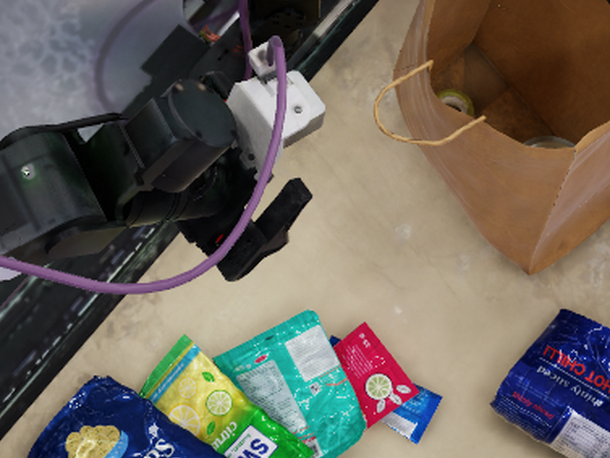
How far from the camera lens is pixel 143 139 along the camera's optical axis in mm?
978

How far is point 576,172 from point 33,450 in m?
0.577

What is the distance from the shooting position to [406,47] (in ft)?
4.583

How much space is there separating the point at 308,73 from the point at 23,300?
385 millimetres

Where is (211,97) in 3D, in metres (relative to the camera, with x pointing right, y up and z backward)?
(-0.064, 0.090, -1.007)

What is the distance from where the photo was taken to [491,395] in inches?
57.14

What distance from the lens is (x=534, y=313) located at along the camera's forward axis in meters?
1.480

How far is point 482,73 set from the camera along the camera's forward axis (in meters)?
1.565

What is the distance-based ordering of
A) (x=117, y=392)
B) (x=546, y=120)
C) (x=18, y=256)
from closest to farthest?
(x=18, y=256), (x=117, y=392), (x=546, y=120)

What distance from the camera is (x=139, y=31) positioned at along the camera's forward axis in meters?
1.565

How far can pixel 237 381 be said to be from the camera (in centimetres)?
143.0

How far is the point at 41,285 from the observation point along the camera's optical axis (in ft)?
4.838

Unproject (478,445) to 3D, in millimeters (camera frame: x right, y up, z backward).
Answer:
(171, -214, -1435)

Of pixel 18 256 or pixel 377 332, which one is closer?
pixel 18 256

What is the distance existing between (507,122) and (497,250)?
0.156 m

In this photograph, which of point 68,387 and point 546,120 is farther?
point 546,120

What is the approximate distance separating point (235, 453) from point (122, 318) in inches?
7.34
